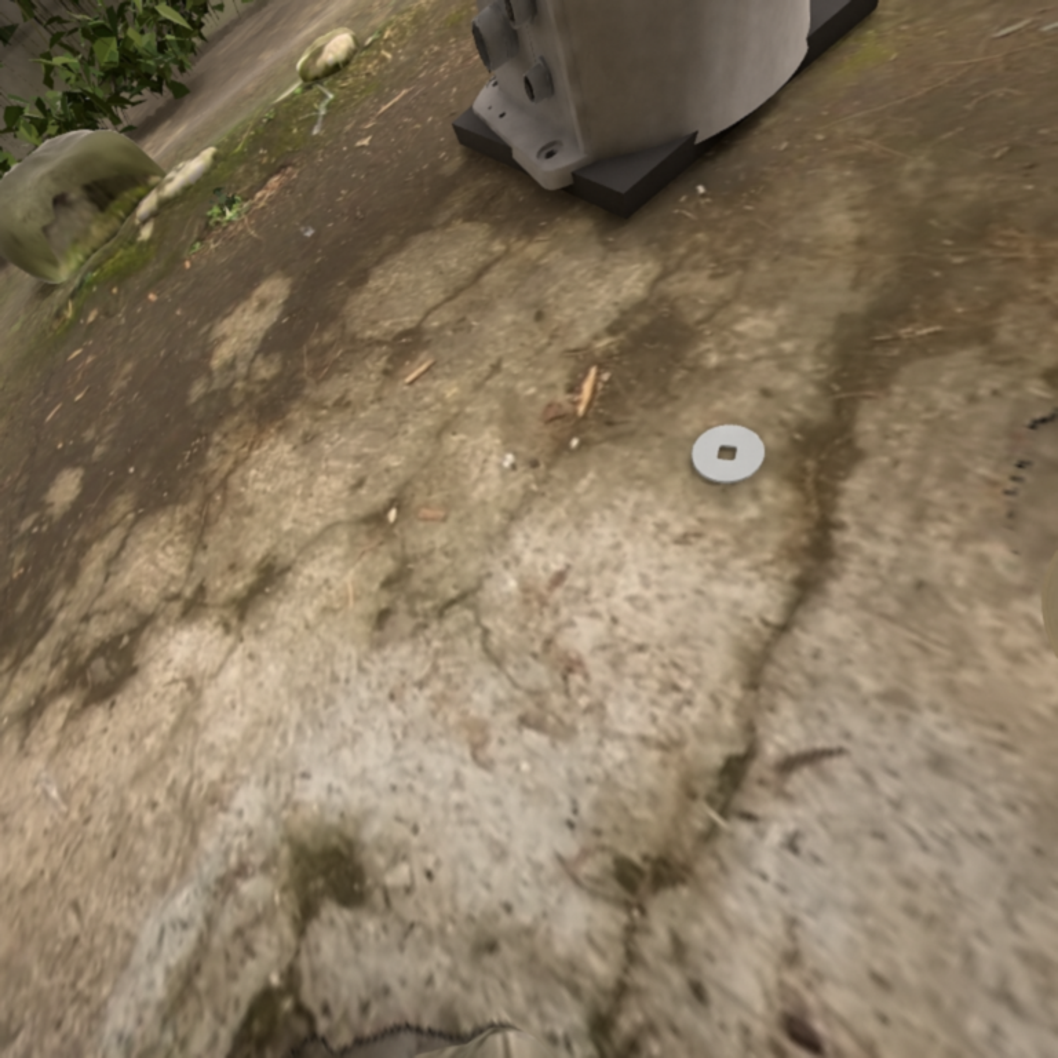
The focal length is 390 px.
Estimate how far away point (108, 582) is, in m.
0.263
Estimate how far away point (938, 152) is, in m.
0.168
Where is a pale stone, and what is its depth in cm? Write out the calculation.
Location: (190, 167)
Endpoints: (139, 220), (214, 146)
Size in the image = √((214 − 139)² + (220 − 146)²) = 105 px
True size ≈ 12.9 cm
Depth = focal length × true size / size in the image = 390 × 12.9 / 105 = 47.9 cm
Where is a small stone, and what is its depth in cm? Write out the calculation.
Location: (336, 51)
Endpoints: (296, 70), (358, 40)
Size in the image = √((358 − 296)² + (70 − 40)²) = 69 px
True size ≈ 8.1 cm
Depth = focal length × true size / size in the image = 390 × 8.1 / 69 = 45.8 cm
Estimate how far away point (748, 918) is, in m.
0.104
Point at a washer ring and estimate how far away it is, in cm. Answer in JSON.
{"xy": [723, 471], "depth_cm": 14.7}
